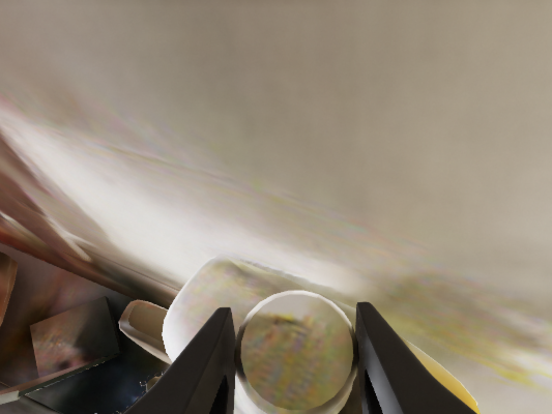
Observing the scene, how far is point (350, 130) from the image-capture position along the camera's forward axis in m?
0.065

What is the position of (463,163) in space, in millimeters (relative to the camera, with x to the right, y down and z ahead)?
(25, -6, 61)

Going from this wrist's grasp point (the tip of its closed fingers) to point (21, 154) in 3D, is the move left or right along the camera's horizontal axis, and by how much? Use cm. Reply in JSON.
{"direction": "left", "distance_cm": 8.2}

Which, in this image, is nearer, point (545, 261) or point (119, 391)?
point (545, 261)

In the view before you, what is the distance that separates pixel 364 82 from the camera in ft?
0.184

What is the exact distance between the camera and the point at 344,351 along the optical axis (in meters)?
0.092

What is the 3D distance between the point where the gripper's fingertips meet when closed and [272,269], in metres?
0.027

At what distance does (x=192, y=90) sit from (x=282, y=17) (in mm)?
25

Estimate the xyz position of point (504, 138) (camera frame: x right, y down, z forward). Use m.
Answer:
(0.028, -0.008, 0.054)

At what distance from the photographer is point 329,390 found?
89 mm

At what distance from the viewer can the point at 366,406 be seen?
0.316ft

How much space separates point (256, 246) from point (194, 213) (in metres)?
0.019

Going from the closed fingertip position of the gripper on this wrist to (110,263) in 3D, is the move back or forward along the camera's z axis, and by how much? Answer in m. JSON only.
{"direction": "forward", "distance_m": 0.127}

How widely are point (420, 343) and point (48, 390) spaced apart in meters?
0.208

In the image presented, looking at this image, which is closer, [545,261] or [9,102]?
[545,261]

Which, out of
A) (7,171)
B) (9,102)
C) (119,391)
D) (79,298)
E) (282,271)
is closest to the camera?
(9,102)

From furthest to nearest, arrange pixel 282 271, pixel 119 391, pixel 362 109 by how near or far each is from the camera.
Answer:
pixel 119 391 → pixel 282 271 → pixel 362 109

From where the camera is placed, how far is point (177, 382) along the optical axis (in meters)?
0.075

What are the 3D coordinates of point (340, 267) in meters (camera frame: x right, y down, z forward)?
(0.016, 0.015, 0.111)

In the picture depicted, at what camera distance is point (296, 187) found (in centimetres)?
8.6

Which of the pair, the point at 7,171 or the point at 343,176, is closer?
the point at 343,176

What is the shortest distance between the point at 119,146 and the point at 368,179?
0.198ft

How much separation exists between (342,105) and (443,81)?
15mm

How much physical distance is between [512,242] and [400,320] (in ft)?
0.195

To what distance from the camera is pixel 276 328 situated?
94mm

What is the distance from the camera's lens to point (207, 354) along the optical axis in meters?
0.084

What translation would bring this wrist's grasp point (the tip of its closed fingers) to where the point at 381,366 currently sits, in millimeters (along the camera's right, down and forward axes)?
(14, -1, -32)
